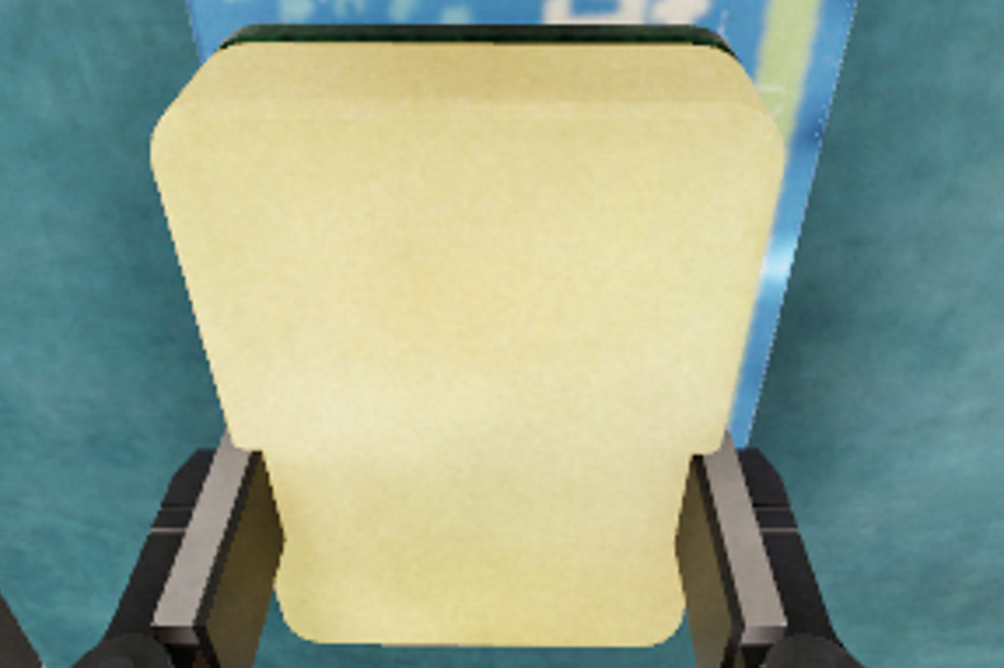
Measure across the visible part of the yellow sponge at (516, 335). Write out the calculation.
Actual span ≈ 7.1 cm
Edges: (203, 335), (744, 335)
Apparent span = 744 − 203 = 541 px
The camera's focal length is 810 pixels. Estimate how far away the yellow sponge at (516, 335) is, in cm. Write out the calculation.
Distance = focal length × actual span / apparent span = 810 × 7.1 / 541 = 10.6 cm
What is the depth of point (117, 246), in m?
0.24
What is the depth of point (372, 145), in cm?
9.0
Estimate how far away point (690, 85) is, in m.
0.09
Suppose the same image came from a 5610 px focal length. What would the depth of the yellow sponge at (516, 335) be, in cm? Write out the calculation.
Distance = focal length × actual span / apparent span = 5610 × 7.1 / 541 = 73.6 cm
